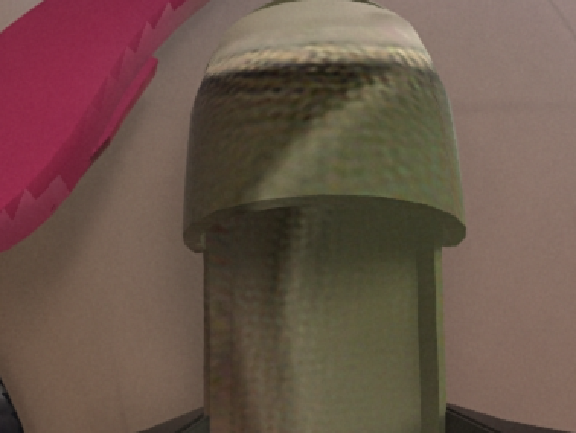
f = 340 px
**Question:** What's the z-distance of the pink slipper at <83, 64> from the camera (inches)?
**Answer:** 4.7 inches

**Question:** Estimate depth: the green slipper at <339, 322>. I need it in inches.
**Answer:** 3.9 inches

**Question:** Please report the distance between the lens and the surface at <281, 246>. I need it in inches.
**Answer:** 4.3 inches

**Question:** Along the viewing direction, how far away is the surface at <200, 182> (inches)?
**Answer:** 3.2 inches

**Question:** Not the pixel distance, the real one: how far is the pink slipper at <83, 64> from the green slipper at <339, 322> (inches)?
**Answer:** 5.6 inches

**Question:** Can you tell how far the surface at <336, 290> is from the camera (inches)?
**Answer:** 4.0 inches

**Question:** Camera distance of the surface at <421, 48> (inches)?
**Answer:** 4.2 inches

**Question:** Need depth of the surface at <8, 34> from the camera. I need it in inches.
**Answer:** 4.4 inches

